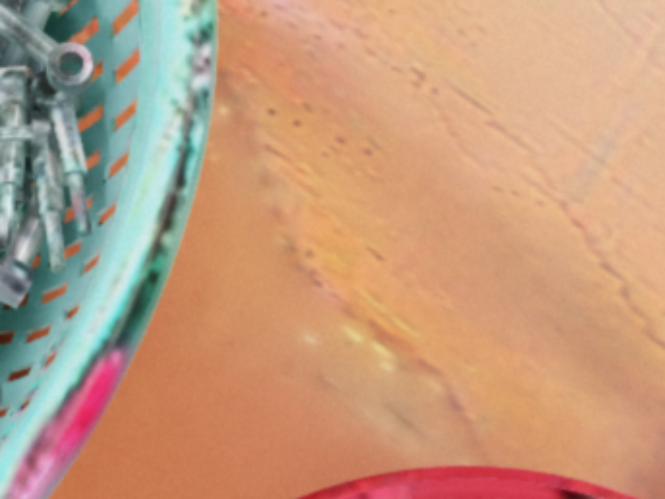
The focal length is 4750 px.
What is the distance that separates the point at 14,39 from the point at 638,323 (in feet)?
0.544

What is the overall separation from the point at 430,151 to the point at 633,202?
1.92 inches

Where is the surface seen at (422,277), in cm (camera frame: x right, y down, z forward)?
(2.1, 0.6, 109.9)

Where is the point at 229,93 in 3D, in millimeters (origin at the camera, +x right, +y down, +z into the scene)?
(-24, -36, 1107)

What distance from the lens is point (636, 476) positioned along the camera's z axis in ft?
3.580

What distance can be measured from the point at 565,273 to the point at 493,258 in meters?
0.017

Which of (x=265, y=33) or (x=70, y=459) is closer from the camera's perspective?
(x=70, y=459)

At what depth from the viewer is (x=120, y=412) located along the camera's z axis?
3.550 ft

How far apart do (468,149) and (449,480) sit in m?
0.124

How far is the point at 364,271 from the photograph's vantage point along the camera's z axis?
1.098 metres

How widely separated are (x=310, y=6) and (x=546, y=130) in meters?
0.062

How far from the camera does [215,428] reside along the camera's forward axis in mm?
1084

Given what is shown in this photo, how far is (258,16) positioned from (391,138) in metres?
0.043

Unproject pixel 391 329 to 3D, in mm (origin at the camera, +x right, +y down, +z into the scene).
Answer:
(14, 18, 1095)

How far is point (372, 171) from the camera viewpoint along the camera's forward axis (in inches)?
43.52

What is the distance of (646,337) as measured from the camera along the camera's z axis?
110.1cm

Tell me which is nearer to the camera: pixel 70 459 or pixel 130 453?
pixel 70 459

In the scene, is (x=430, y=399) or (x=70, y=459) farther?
(x=430, y=399)

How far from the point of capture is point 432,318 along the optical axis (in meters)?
1.097

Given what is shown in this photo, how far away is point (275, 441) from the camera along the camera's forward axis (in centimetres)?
108.4

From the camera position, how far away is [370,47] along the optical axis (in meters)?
1.114
